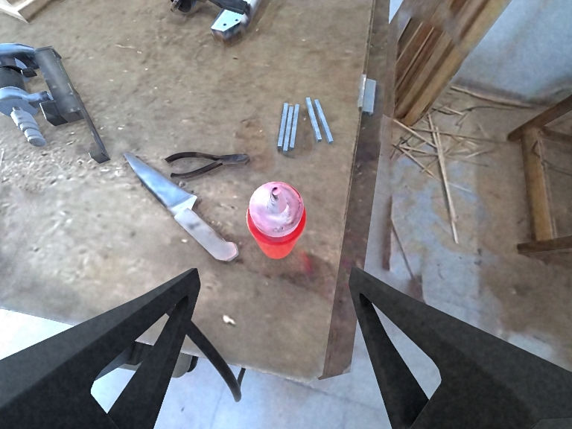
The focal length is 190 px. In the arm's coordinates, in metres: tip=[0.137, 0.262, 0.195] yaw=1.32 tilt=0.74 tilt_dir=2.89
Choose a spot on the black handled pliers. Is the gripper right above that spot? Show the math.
Black handled pliers: pixel (224, 160)
Where the gripper would land: (276, 274)
Gap right in the picture: about -0.101 m
Gap up in the picture: about 0.208 m
Picture right, in the arm's axes = (cos(yaw), sin(yaw)) = (cos(1.32), sin(1.32)) = (0.248, 0.969)
Picture up, in the arm's axes = (-sin(yaw), cos(yaw)) = (-0.969, 0.248)
Move = gap right * picture right + gap up * picture up = -0.101 * (0.248, 0.969) + 0.208 * (-0.969, 0.248) = (-0.227, -0.046) m
Goal = tip + move = (0.137, 0.262) + (-0.227, -0.046) = (-0.090, 0.216) m
Length of the move = sqrt((-0.227)^2 + (-0.046)^2) = 0.232 m
Lined up (within 0.02 m)? 0.232 >= 0.02, so no
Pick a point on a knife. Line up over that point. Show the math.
Knife: pixel (208, 238)
Where the gripper would land: (276, 274)
Gap right in the picture: about -0.110 m
Gap up in the picture: about 0.056 m
Picture right, in the arm's axes = (cos(yaw), sin(yaw)) = (cos(1.32), sin(1.32)) = (0.248, 0.969)
Picture up, in the arm's axes = (-sin(yaw), cos(yaw)) = (-0.969, 0.248)
Move = gap right * picture right + gap up * picture up = -0.110 * (0.248, 0.969) + 0.056 * (-0.969, 0.248) = (-0.082, -0.093) m
Goal = tip + move = (0.137, 0.262) + (-0.082, -0.093) = (0.055, 0.169) m
Length of the move = sqrt((-0.082)^2 + (-0.093)^2) = 0.124 m
Lined up before the move (within 0.02 m)? 0.124 >= 0.02, so no
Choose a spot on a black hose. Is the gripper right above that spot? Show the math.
Black hose: pixel (231, 380)
Where the gripper would land: (276, 274)
Gap right in the picture: about -0.062 m
Gap up in the picture: about -0.139 m
Picture right, in the arm's axes = (cos(yaw), sin(yaw)) = (cos(1.32), sin(1.32)) = (0.248, 0.969)
Picture up, in the arm's axes = (-sin(yaw), cos(yaw)) = (-0.969, 0.248)
Move = gap right * picture right + gap up * picture up = -0.062 * (0.248, 0.969) + (-0.139) * (-0.969, 0.248) = (0.119, -0.095) m
Goal = tip + move = (0.137, 0.262) + (0.119, -0.095) = (0.256, 0.167) m
Length of the move = sqrt(0.119^2 + (-0.095)^2) = 0.152 m
Lined up (within 0.02 m)? 0.152 >= 0.02, so no
